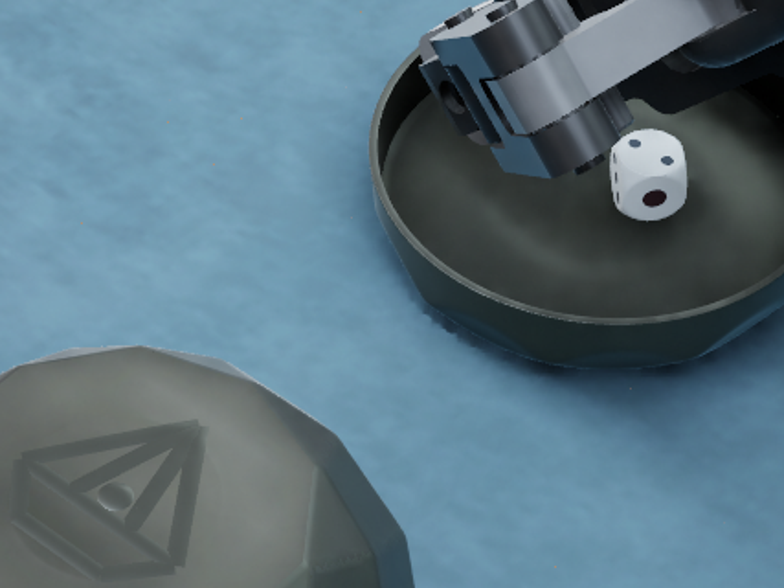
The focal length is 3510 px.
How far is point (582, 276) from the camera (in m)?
0.60
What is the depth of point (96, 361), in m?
0.42
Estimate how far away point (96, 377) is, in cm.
42.0
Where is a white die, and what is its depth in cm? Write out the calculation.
Position in the image: (639, 168)
Opposite edges: (648, 128), (648, 220)
Apparent size = 220 - 128 = 92 px
Physical size ≈ 1.6 cm
Distance = focal length * physical size / apparent size = 3510 * 1.6 / 92 = 61.0 cm
